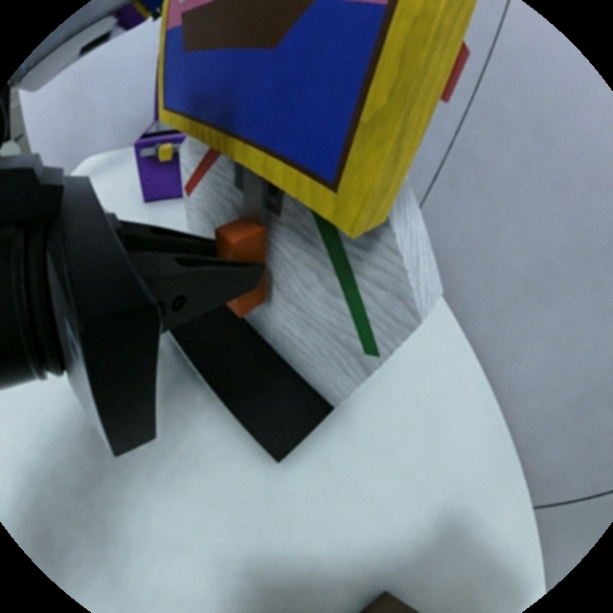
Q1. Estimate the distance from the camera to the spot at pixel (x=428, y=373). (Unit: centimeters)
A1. 21.8

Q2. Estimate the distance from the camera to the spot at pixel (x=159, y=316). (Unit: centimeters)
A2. 4.0

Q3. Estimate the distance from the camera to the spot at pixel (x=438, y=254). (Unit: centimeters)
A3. 29.4

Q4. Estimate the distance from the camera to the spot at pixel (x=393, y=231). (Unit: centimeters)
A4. 7.3

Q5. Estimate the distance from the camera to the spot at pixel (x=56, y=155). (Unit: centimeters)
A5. 35.2

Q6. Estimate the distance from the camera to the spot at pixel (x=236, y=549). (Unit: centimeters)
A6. 11.0

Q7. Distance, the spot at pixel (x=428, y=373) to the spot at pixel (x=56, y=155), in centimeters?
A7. 88.7

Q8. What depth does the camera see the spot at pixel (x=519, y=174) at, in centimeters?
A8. 16.2

